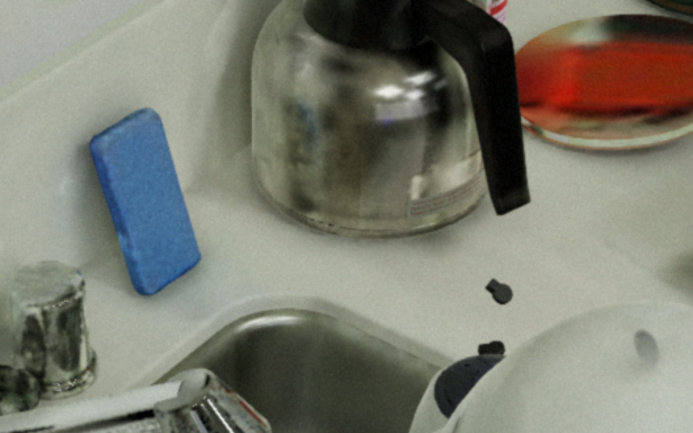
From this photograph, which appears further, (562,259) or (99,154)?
(562,259)

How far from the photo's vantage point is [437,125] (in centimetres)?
130.3

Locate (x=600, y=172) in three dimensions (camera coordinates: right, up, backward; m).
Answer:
(0.171, 0.030, -1.417)

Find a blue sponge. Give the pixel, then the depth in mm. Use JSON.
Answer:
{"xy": [159, 197], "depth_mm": 1285}

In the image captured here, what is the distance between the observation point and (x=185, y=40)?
1.325 metres

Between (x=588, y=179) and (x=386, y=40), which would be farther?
(x=588, y=179)

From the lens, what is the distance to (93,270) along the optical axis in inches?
51.86

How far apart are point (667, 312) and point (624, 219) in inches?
33.58

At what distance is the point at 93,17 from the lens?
1.257m

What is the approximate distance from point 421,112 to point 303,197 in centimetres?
10.2

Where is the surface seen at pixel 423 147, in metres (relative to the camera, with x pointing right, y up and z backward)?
(0.048, 0.043, -1.307)

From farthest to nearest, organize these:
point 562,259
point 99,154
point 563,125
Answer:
point 563,125 → point 562,259 → point 99,154

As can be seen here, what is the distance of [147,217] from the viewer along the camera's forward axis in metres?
1.279

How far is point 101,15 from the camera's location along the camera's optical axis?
4.143 ft

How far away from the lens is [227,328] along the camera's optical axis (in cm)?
129.6

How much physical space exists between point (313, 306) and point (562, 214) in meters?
0.186

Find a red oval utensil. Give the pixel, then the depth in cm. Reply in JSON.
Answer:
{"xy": [645, 68], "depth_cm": 147.5}

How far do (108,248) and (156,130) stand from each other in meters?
0.100

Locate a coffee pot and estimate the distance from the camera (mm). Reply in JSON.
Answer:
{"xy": [412, 57], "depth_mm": 1297}

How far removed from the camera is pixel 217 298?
129.8 cm
